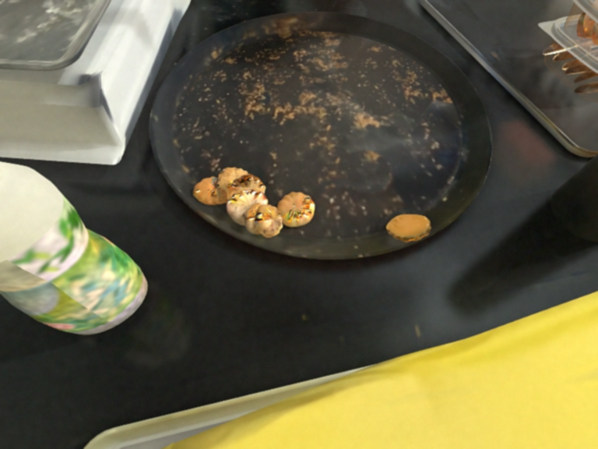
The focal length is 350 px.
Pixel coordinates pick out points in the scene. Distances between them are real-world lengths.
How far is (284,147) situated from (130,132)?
172 mm

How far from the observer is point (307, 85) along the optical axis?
1.537 ft

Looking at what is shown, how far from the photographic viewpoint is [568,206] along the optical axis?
0.360 m

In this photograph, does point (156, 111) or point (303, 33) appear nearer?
point (156, 111)

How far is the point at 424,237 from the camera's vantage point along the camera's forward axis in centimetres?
34.4

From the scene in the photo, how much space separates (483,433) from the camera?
0.238 meters

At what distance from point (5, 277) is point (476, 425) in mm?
308

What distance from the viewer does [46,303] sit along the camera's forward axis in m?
0.235

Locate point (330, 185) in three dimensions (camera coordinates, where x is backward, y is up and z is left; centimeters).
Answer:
(-38.8, 4.3, -3.5)

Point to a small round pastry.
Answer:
(290, 207)

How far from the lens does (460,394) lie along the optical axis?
25.1 centimetres

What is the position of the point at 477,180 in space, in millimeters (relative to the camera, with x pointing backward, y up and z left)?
(-383, 48, -194)

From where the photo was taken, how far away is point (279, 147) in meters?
0.414

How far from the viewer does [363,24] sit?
526 millimetres

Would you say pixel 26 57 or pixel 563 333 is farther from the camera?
pixel 26 57

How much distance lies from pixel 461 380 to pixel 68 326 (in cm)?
29.7

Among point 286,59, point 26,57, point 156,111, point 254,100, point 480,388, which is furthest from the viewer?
point 286,59

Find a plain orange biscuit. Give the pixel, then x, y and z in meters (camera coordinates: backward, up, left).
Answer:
(401, 224), at (-0.354, 0.000, -0.103)

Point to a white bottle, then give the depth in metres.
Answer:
[64,254], 0.215 metres

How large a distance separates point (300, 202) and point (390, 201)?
9.9cm
